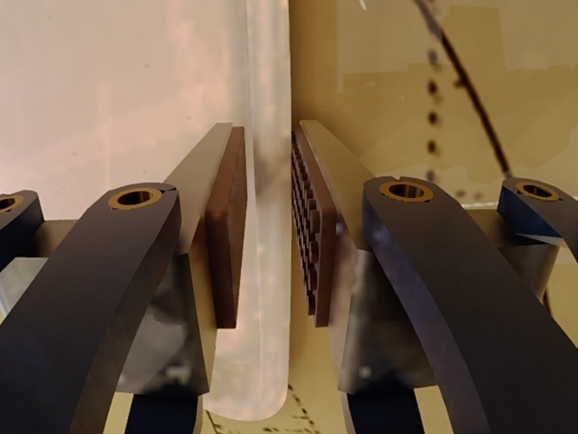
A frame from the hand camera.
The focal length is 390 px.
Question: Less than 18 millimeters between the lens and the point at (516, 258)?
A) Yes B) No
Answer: B

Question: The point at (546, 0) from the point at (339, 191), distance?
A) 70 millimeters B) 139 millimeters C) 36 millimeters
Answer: A

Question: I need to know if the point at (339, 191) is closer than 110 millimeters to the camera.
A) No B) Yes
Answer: B

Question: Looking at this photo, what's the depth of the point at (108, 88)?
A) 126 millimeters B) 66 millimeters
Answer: A

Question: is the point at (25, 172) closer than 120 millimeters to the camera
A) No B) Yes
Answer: A

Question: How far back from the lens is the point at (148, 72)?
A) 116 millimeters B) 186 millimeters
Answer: A

